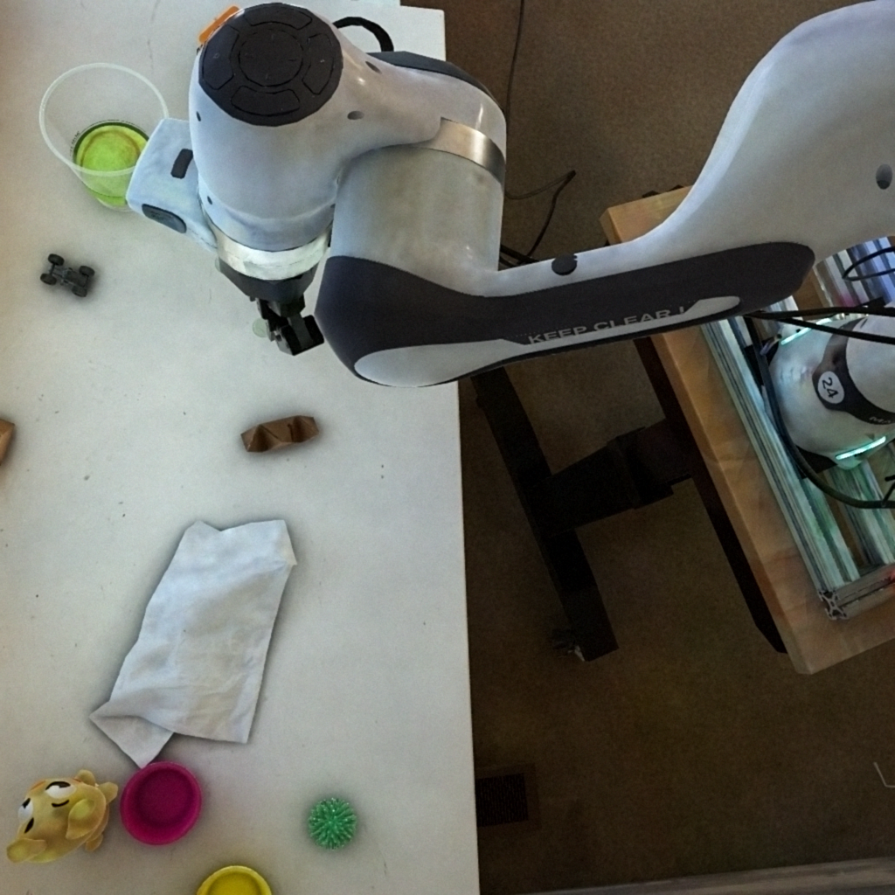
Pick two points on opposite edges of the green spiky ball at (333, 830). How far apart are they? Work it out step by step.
Real size ≈ 3.8 cm
Edge pixels: (326, 800), (338, 848)
Apparent size = √((338 − 326)² + (848 − 800)²) = 49 px
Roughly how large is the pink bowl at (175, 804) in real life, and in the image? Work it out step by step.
Real size ≈ 6.0 cm
Edge pixels: (160, 762), (160, 845)
Apparent size = 845 − 762 = 83 px
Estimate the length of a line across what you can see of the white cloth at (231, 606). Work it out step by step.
Real size ≈ 21.0 cm
Edge pixels: (151, 760), (276, 520)
Apparent size = √((276 − 151)² + (760 − 520)²) = 271 px
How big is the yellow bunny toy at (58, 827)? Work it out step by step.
Real size ≈ 6.6 cm
Edge pixels: (48, 861), (76, 774)
Apparent size = √((76 − 48)² + (861 − 774)²) = 91 px
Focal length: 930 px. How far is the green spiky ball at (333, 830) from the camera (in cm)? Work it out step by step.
Depth = focal length × real size / apparent size = 930 × 3.8 / 49 = 72.1 cm
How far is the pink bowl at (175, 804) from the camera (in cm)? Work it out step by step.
Depth = focal length × real size / apparent size = 930 × 6.0 / 83 = 67.2 cm
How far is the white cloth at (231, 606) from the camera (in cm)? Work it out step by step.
Depth = focal length × real size / apparent size = 930 × 21.0 / 271 = 72.1 cm
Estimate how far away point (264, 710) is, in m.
0.760
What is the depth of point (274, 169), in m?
0.472
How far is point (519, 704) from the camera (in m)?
1.903
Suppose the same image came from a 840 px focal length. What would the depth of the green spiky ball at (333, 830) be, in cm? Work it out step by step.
Depth = focal length × real size / apparent size = 840 × 3.8 / 49 = 65.1 cm
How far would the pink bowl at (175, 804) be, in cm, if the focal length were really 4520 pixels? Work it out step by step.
Depth = focal length × real size / apparent size = 4520 × 6.0 / 83 = 326.7 cm
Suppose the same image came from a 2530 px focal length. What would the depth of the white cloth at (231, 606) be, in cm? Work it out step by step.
Depth = focal length × real size / apparent size = 2530 × 21.0 / 271 = 196.1 cm
